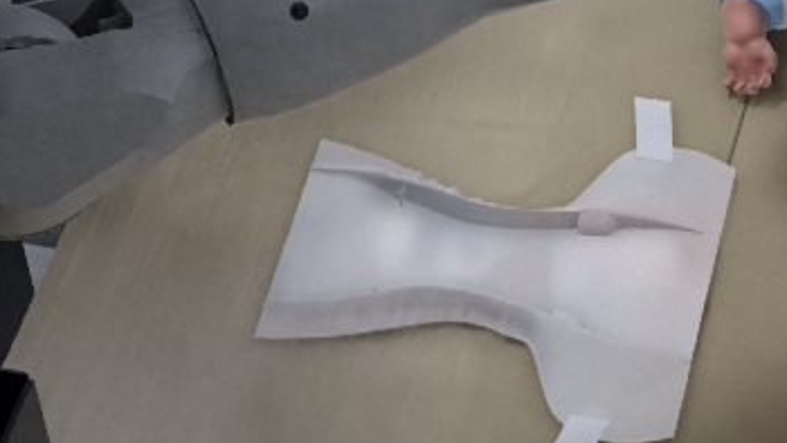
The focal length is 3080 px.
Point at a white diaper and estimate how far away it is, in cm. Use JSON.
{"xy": [644, 277], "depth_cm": 195.5}
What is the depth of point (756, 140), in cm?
202.9
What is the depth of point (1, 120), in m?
1.62
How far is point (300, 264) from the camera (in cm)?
197.8
